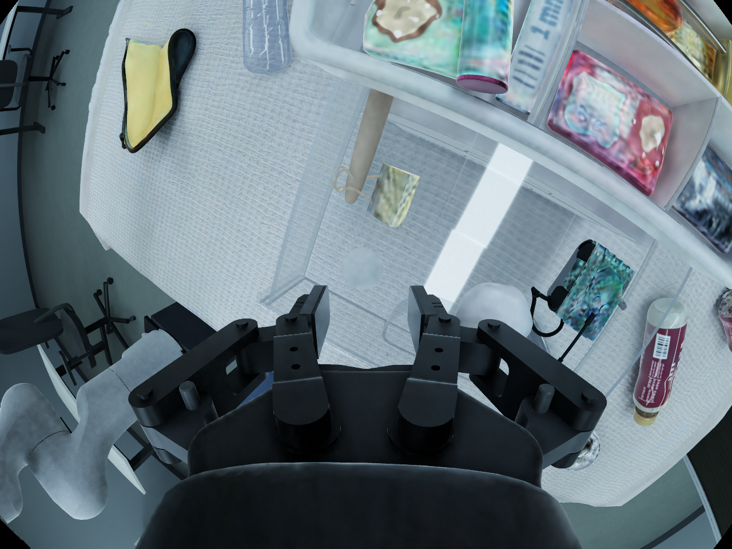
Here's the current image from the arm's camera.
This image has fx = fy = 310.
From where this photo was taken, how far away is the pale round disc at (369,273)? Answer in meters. About 0.168 meters
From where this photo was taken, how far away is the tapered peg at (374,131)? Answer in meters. About 0.142 meters
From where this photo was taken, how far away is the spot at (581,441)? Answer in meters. About 0.061 meters
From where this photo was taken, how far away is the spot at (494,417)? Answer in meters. About 0.064 meters
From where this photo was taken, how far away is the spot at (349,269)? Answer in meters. About 0.169 meters
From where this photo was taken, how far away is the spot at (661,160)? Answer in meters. About 0.070 meters
